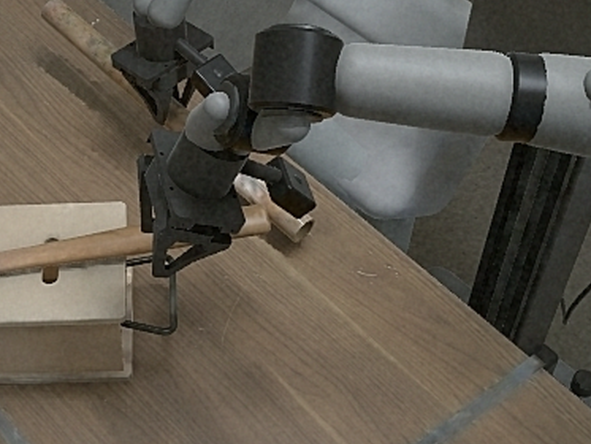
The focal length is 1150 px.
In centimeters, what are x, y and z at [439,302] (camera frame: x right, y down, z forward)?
(15.3, 8.6, 125.5)

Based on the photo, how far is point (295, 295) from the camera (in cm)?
124.9

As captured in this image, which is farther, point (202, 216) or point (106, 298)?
point (106, 298)

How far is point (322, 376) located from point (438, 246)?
4.239ft

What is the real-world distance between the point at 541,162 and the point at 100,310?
0.701 meters

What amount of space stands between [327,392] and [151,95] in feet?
1.246

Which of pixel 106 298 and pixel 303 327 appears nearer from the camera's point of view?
pixel 106 298

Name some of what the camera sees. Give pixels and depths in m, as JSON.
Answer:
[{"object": "wooden box", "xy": [70, 344], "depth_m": 1.118}, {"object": "hammer", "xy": [122, 243], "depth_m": 1.113}, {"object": "mottled brown cylinder", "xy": [72, 22], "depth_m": 1.376}]

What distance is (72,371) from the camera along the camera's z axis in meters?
1.154

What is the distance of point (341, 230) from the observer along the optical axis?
1313mm

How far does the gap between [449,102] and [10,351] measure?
1.757ft

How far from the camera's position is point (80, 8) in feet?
5.064

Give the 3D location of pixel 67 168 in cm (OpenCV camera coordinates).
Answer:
(-27.2, -6.3, 135.1)

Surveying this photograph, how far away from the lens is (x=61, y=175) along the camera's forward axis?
134.4 centimetres

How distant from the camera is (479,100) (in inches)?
32.10

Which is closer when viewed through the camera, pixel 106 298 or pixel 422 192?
pixel 106 298

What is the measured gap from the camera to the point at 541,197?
5.249ft

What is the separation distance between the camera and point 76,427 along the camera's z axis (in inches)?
44.36
